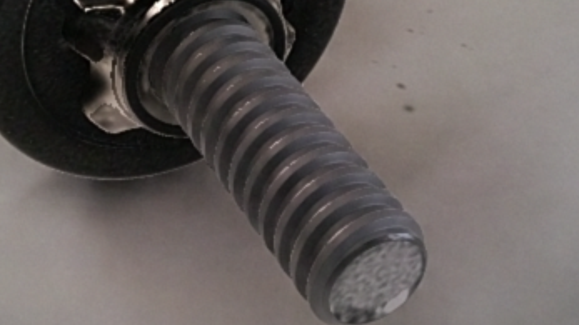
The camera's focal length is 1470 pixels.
closer one? the spot at (451, 217) / the spot at (147, 19)
The spot at (147, 19) is nearer.
closer one? the spot at (64, 39) / the dumbbell bar @ (291, 199)
The dumbbell bar @ (291, 199) is nearer.
closer one? the spot at (361, 22) / the spot at (139, 25)
The spot at (139, 25) is nearer.
What's the camera's distance to the silver star nut @ (134, 5)?
11.7 inches from the camera.
From this vantage point, how far off is the spot at (29, 37)?
12.1 inches, roughly.
Give me the depth of the spot at (22, 230).
The camera is 13.0 inches from the spot at (22, 230).
